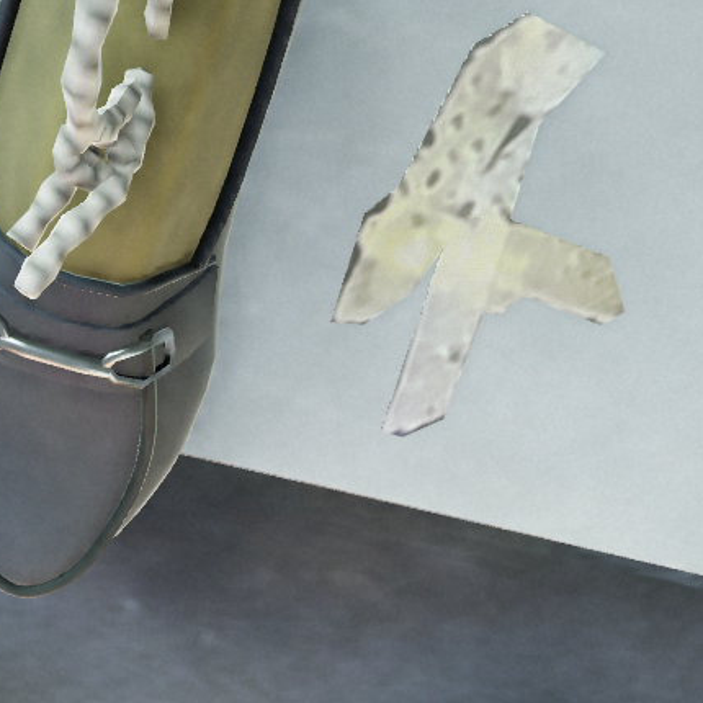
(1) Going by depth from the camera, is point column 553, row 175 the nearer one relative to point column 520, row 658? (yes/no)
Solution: yes
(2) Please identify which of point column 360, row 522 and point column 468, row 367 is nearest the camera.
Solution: point column 468, row 367
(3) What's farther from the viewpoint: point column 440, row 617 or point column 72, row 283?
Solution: point column 440, row 617
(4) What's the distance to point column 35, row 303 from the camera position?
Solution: 191 mm
